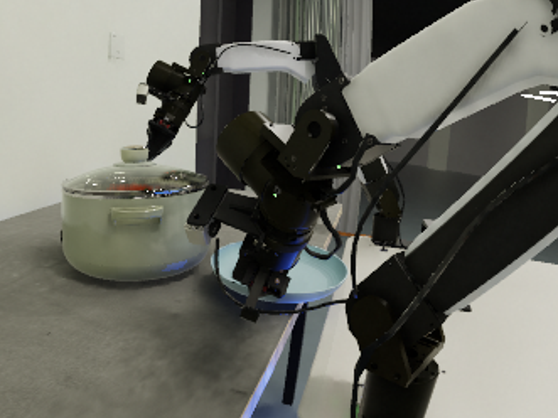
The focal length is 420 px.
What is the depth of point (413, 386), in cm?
28.5
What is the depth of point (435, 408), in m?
0.341
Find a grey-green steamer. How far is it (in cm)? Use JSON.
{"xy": [95, 226], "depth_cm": 55.8}
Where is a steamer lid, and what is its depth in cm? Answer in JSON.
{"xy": [155, 177], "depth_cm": 57.9}
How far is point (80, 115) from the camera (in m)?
1.167
